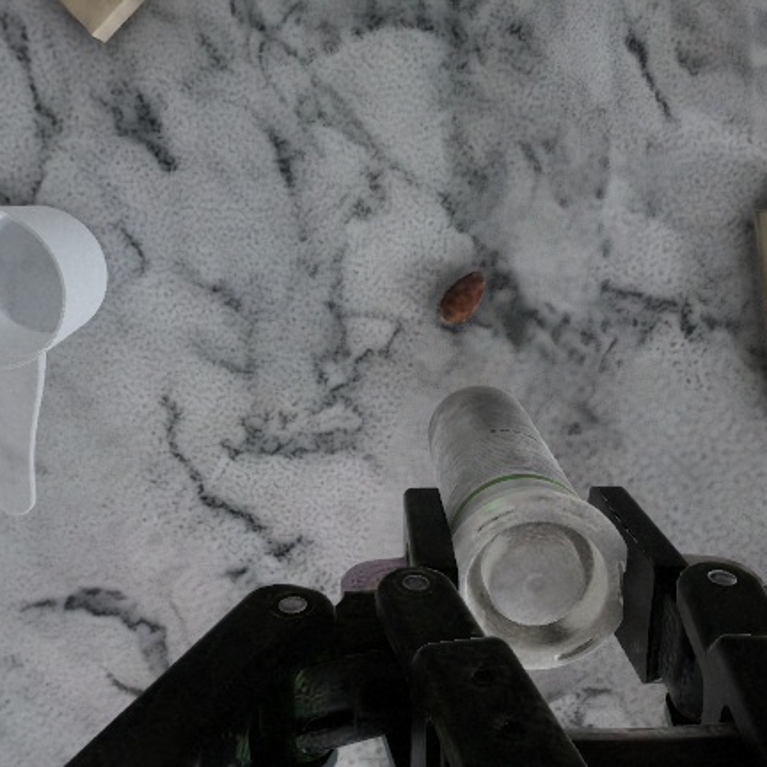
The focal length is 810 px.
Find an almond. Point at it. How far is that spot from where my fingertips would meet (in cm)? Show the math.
Where the fingertips would meet: pixel (509, 529), depth ~ 16.9 cm
Almond: pixel (466, 297), depth ~ 28.2 cm
Ahead = object depth - fingertip depth = 28.2 - 16.9 = 11.3 cm
Right of the fingertips ~ 0.6 cm
Down from the fingertips ~ -6.0 cm
Straight-line distance = sqrt(ahead**2 + right**2 + down**2) = sqrt(11.3**2 + 0.6**2 + (-6.0)**2) = 12.8 cm
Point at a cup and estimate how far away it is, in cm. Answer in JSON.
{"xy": [15, 325], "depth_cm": 28.6}
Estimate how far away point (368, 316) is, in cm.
29.2
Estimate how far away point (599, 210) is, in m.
0.283
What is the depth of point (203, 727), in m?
0.091
